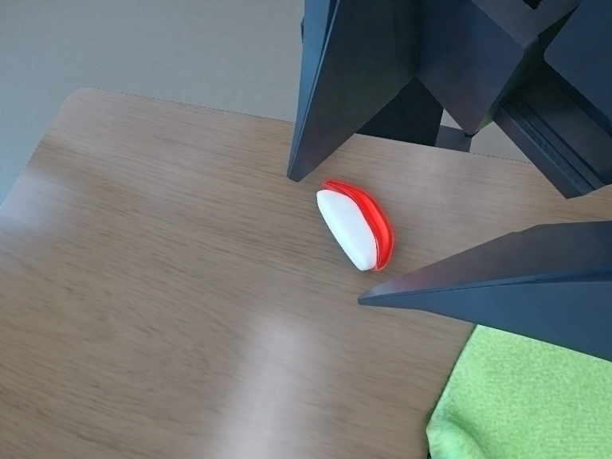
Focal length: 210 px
Q1. is pixel (453, 29) closer than 2.7 cm to the camera
Return a boolean.
A1. false

Q2. If you measured straight from pixel (318, 305) to pixel (449, 280) with a ruler, what would you get? Round it.
A2. 9 cm

Q3. depth of pixel (318, 305)
Round it.
A3. 14 cm

Q4. Give me the range from the camera to pixel (575, 352). Round it.
A4. 12 cm

Q5. What is the depth value of pixel (449, 280)? Round it.
A5. 6 cm

Q6. In terms of distance from the camera, does pixel (60, 217) exceed pixel (449, 242)? Return a boolean.
A6. true

Q7. What depth does the camera see pixel (20, 295) at? Round it.
A7. 16 cm

